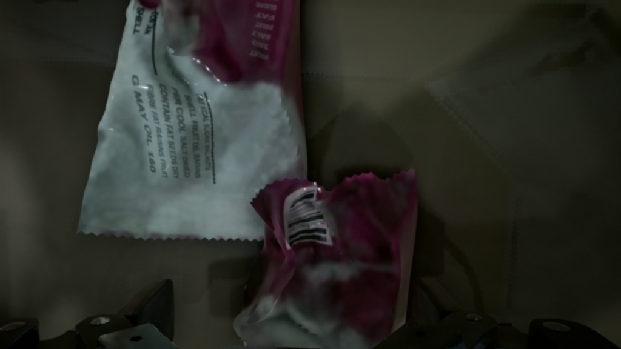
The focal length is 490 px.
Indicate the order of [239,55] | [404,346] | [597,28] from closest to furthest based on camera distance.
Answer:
[404,346]
[239,55]
[597,28]

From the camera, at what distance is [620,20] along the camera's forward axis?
0.580ft

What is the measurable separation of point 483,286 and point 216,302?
3.99 inches

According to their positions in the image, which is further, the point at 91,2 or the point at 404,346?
the point at 91,2

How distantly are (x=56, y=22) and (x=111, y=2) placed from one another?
0.021 m

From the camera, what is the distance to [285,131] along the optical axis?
164 mm

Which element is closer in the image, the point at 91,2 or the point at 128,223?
the point at 128,223

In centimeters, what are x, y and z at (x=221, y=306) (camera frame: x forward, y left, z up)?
(18.8, 3.4, -5.1)

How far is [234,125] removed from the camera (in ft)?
0.514

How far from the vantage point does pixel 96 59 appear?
0.589 ft

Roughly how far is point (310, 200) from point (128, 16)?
0.078m

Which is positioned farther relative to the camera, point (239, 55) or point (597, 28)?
point (597, 28)

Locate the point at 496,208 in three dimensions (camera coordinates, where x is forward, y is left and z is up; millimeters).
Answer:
(183, -69, -13)

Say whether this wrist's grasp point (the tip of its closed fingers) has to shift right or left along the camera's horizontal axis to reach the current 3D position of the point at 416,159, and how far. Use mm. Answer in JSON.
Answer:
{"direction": "right", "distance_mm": 45}

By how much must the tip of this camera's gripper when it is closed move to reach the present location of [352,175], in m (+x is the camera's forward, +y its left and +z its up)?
(0.000, -0.021, 0.047)

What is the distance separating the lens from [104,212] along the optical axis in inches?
5.82

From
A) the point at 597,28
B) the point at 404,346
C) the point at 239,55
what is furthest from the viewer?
the point at 597,28

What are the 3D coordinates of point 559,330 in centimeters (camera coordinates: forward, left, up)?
(11.5, -5.8, -3.7)

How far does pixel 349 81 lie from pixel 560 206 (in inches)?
3.59

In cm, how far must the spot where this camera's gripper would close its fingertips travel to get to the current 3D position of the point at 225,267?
2.9

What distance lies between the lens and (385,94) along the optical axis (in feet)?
0.590

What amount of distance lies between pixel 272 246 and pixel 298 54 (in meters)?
0.067

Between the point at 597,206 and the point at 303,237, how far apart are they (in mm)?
113

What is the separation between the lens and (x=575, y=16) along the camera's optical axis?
177 millimetres

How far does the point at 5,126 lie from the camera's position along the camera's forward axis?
0.597 feet

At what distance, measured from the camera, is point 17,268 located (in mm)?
187
